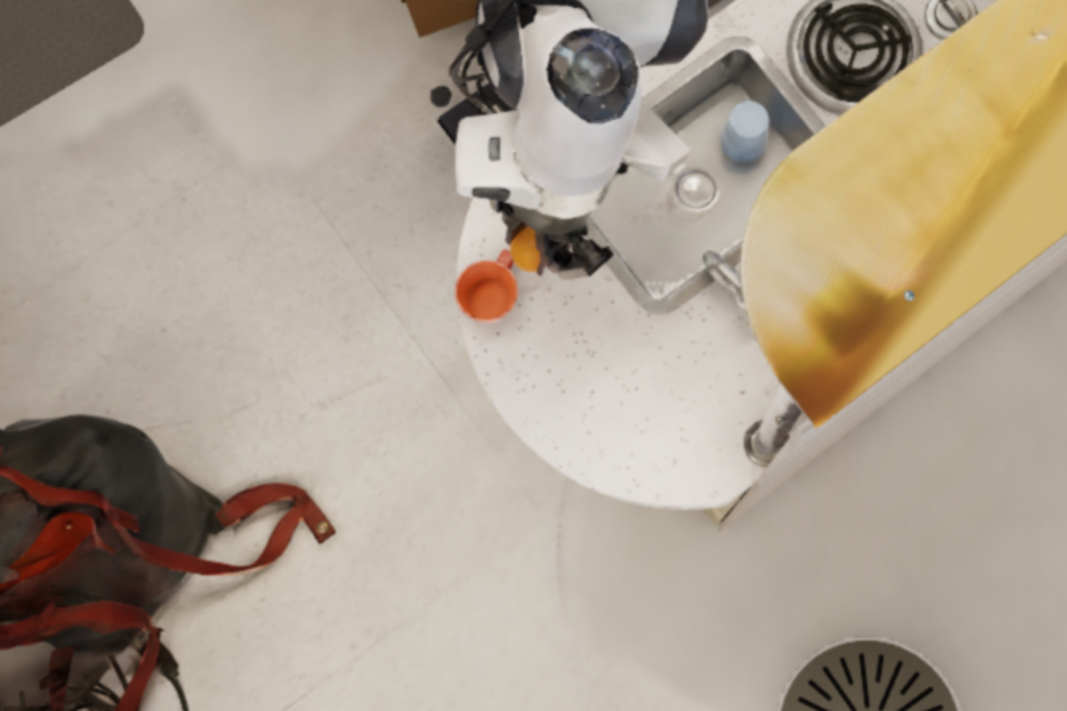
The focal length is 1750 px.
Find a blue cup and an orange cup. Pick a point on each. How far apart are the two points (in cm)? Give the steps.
Blue cup: pixel (745, 131), depth ≈ 170.2 cm
Orange cup: pixel (491, 280), depth ≈ 165.1 cm
Offset in the image plane ≈ 28.0 cm
Depth offset = 170.2 − 165.1 = 5.1 cm
Straight-line distance = √(offset in the image plane² + depth offset²) = √(28.0² + 5.1²) = 28.5 cm
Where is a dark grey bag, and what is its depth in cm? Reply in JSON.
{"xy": [96, 515], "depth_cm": 186.5}
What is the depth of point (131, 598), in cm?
202.7
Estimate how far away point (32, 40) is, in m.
2.285
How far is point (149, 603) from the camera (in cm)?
211.2
